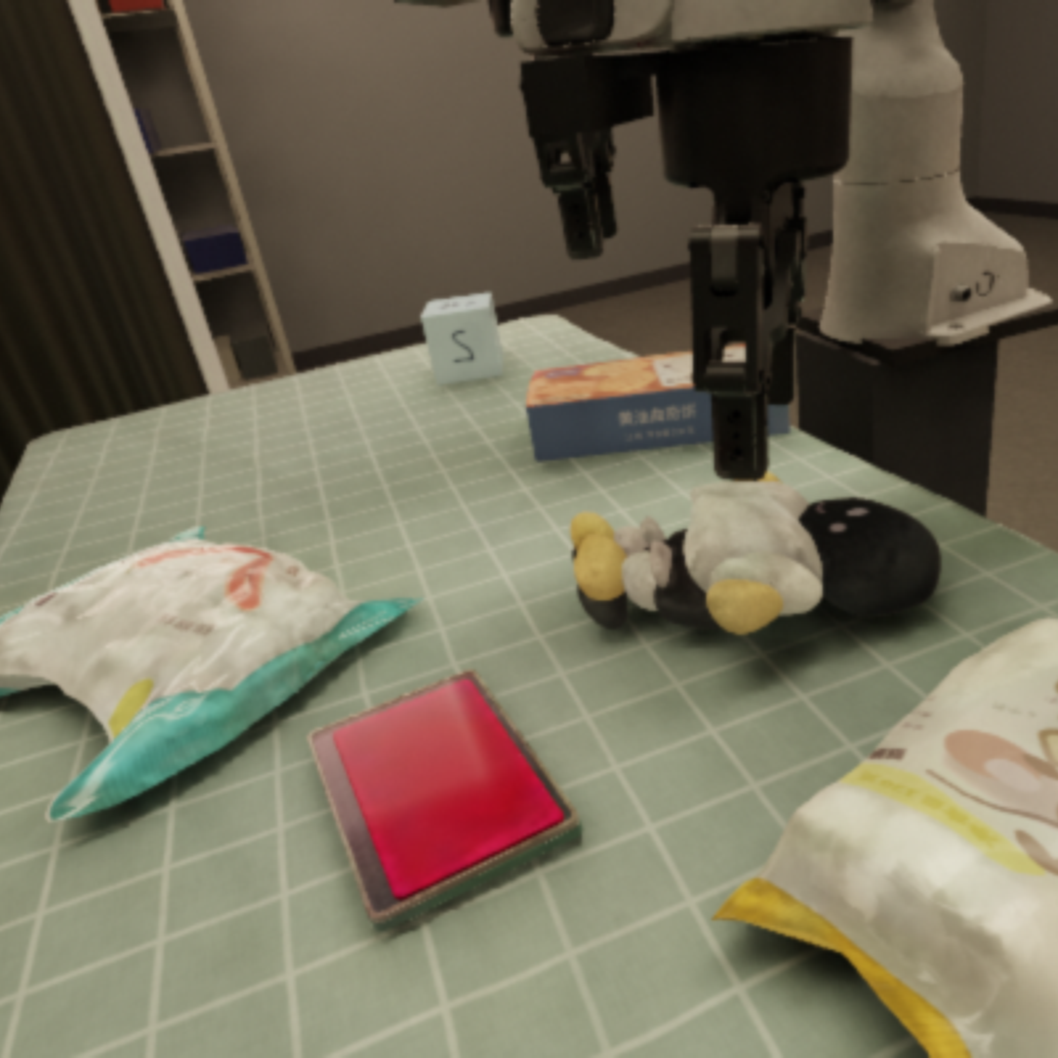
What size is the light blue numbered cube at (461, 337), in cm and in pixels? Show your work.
Actual size ≈ 8.8 cm
Edge pixels: (454, 298), (470, 380)
Size in the image = √((470 - 454)² + (380 - 298)²) = 84 px
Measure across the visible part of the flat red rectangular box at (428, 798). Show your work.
Actual size ≈ 8.4 cm
Edge pixels: (339, 834), (536, 755)
Size in the image = √((536 - 339)² + (834 - 755)²) = 212 px
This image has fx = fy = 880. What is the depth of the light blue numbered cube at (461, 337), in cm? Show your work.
Depth = focal length · actual size / size in the image = 880 · 8.8 / 84 = 92.2 cm
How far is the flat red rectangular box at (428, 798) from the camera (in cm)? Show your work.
Depth = focal length · actual size / size in the image = 880 · 8.4 / 212 = 34.9 cm
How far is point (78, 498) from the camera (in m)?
0.752
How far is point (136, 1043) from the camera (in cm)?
29.5
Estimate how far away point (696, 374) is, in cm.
32.8
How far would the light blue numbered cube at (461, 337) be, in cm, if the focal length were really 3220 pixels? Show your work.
Depth = focal length · actual size / size in the image = 3220 · 8.8 / 84 = 337.3 cm
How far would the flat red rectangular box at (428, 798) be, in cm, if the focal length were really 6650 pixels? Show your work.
Depth = focal length · actual size / size in the image = 6650 · 8.4 / 212 = 263.5 cm
